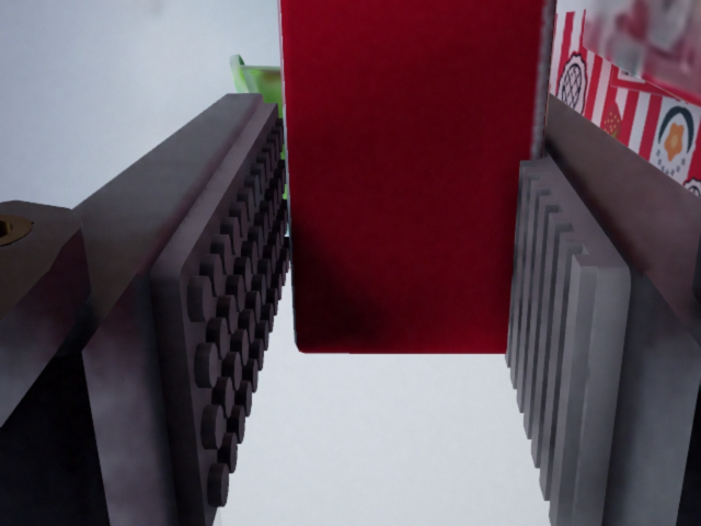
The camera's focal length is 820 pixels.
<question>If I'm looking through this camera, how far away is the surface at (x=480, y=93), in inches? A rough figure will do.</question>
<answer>3 in</answer>
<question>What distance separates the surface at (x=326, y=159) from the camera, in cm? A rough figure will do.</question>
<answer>8 cm</answer>
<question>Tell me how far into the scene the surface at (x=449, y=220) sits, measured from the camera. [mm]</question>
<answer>78 mm</answer>
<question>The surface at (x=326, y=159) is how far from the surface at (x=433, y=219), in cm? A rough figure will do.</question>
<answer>1 cm</answer>
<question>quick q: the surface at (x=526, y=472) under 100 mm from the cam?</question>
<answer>no</answer>
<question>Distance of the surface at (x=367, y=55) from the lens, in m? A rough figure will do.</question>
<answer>0.07 m</answer>
